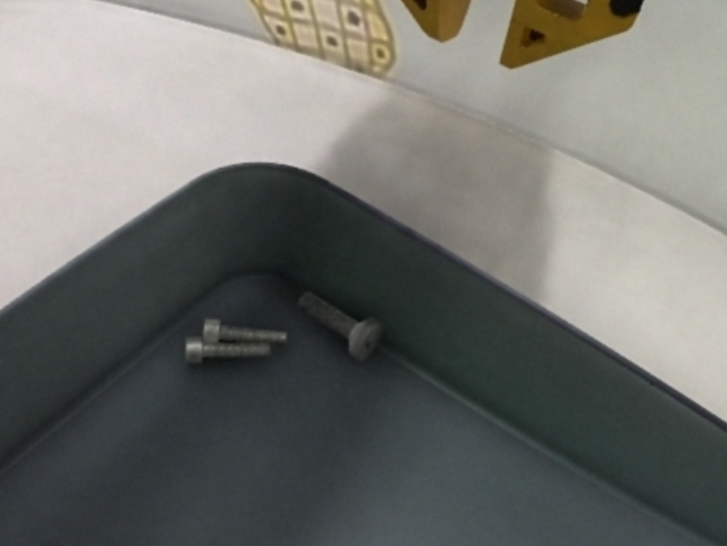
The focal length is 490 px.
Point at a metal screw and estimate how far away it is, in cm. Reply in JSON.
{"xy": [355, 334], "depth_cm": 13.7}
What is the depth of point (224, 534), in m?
0.102
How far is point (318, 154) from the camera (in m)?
0.220
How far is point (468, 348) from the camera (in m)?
0.129
